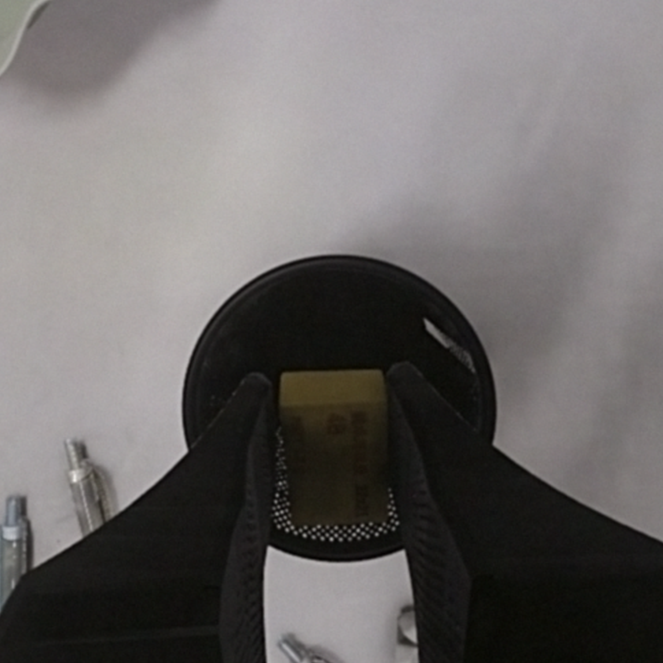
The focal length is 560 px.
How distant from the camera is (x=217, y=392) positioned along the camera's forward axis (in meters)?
0.182

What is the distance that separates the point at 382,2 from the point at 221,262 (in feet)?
0.423

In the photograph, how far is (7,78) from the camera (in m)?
0.235

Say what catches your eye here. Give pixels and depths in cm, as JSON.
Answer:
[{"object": "yellow eraser", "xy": [344, 408], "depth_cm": 10.9}, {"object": "beige grip pen", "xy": [80, 469], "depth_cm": 25.0}]

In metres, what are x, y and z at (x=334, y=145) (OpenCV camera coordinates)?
(0.001, -0.080, 0.238)

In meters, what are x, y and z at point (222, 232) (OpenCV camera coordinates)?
(-0.048, -0.044, 0.244)

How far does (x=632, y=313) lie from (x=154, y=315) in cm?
21.0

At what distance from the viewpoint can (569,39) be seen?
0.756 feet

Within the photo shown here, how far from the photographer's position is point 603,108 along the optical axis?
234 mm

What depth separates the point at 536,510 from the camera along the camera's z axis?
2.65 inches

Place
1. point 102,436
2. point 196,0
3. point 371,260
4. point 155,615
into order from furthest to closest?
point 102,436, point 196,0, point 371,260, point 155,615

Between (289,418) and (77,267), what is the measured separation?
179 mm

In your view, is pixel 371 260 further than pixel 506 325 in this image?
No

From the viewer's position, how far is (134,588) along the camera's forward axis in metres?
0.054

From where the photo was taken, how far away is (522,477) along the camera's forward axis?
0.249 ft

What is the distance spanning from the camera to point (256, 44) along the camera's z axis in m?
0.232

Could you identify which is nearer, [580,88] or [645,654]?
[645,654]

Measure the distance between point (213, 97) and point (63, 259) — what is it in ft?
0.319
